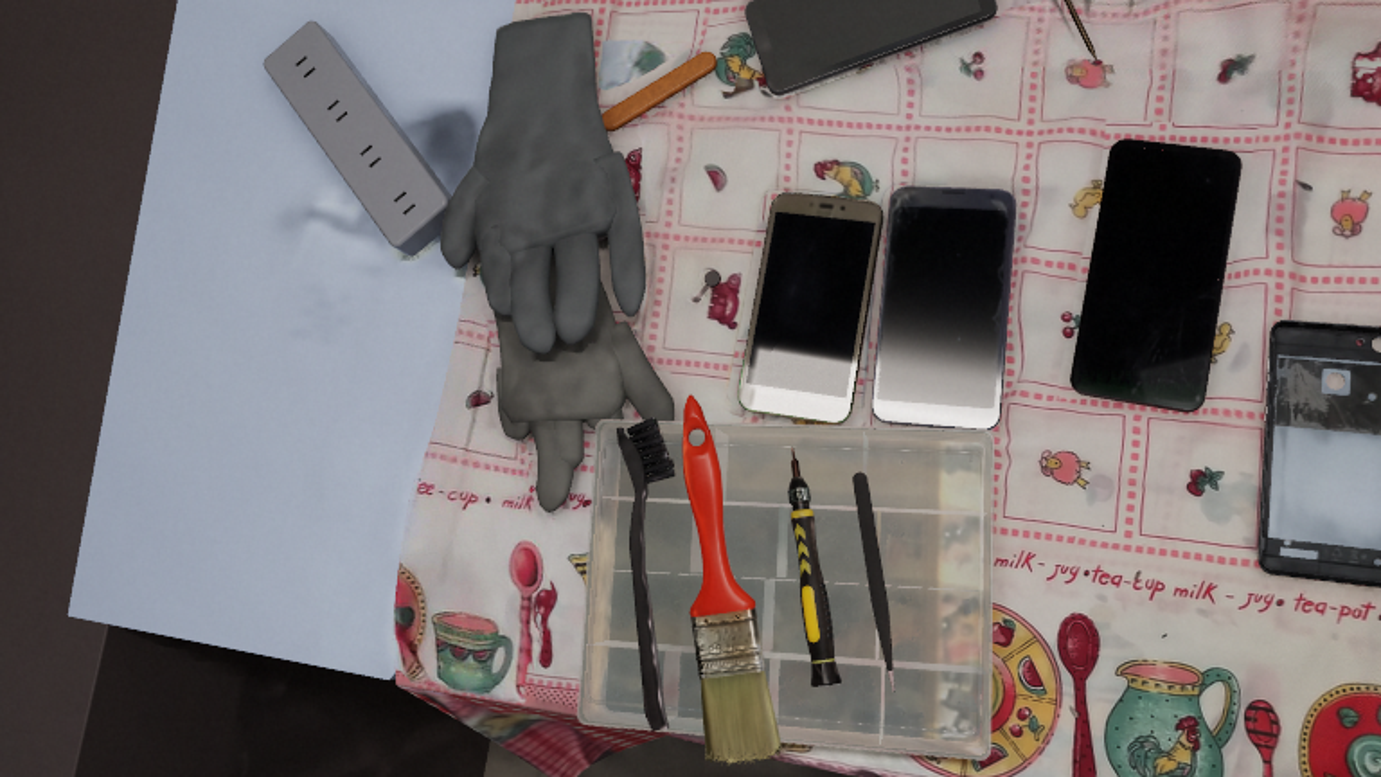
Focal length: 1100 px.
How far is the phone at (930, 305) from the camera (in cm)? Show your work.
Actual span ≈ 7.9 cm
Edges: (881, 302), (1008, 311)
Apparent span = √((1008 - 881)² + (311 - 302)²) = 127 px
Depth = focal length × actual span / apparent span = 1100 × 7.9 / 127 = 68.4 cm
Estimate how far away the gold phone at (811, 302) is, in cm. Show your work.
Actual span ≈ 14.9 cm
Edges: (792, 418), (829, 196)
Apparent span = √((829 - 792)² + (418 - 196)²) = 225 px
Depth = focal length × actual span / apparent span = 1100 × 14.9 / 225 = 72.8 cm
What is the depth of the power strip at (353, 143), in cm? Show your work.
Actual span ≈ 5.4 cm
Edges: (331, 161), (391, 116)
Apparent span = √((391 - 331)² + (161 - 116)²) = 75 px
Depth = focal length × actual span / apparent span = 1100 × 5.4 / 75 = 79.2 cm
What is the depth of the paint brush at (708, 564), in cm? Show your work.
Actual span ≈ 19.4 cm
Edges: (683, 428), (745, 760)
Apparent span = √((745 - 683)² + (760 - 428)²) = 338 px
Depth = focal length × actual span / apparent span = 1100 × 19.4 / 338 = 63.1 cm
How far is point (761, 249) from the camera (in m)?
0.74
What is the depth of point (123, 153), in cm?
86.5
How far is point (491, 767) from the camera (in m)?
1.55
